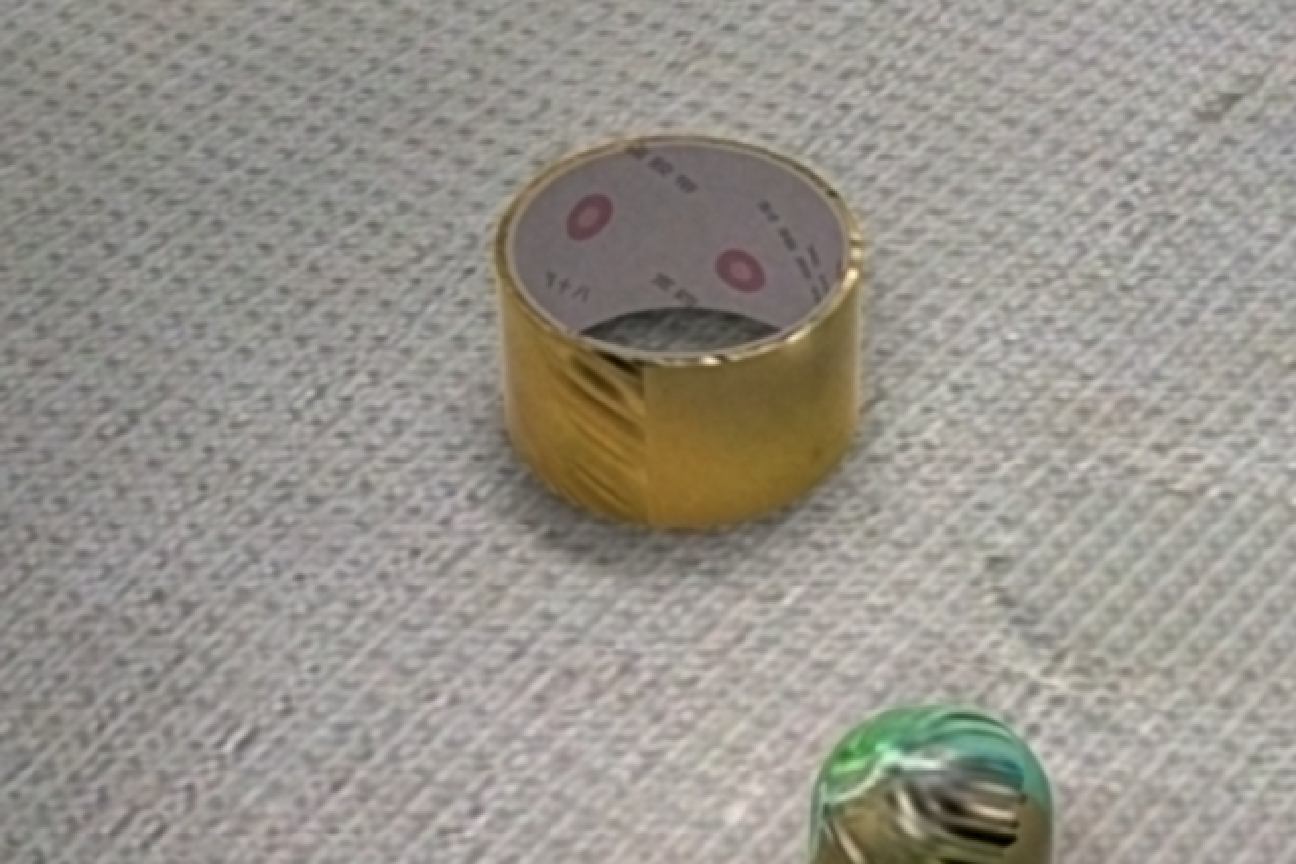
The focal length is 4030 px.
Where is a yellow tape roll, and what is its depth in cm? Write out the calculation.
Position in the image: (668, 205)
Opposite edges: (677, 133), (677, 526)
Apparent span = 526 - 133 = 393 px
Actual span ≈ 10.0 cm
Depth = focal length × actual span / apparent span = 4030 × 10.0 / 393 = 102.5 cm
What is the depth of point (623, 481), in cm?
95.3
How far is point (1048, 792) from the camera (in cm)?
83.6
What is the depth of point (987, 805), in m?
0.821
